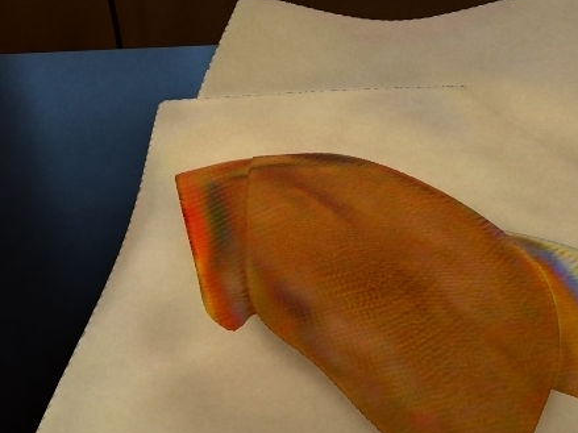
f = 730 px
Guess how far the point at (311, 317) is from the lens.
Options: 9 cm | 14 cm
14 cm
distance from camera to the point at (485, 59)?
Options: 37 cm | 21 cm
21 cm
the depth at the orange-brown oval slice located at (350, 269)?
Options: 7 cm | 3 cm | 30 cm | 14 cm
14 cm
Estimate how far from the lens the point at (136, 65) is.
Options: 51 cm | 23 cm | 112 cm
23 cm
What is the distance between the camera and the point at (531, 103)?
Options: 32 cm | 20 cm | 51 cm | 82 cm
20 cm
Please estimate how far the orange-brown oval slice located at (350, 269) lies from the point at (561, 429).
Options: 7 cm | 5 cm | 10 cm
5 cm
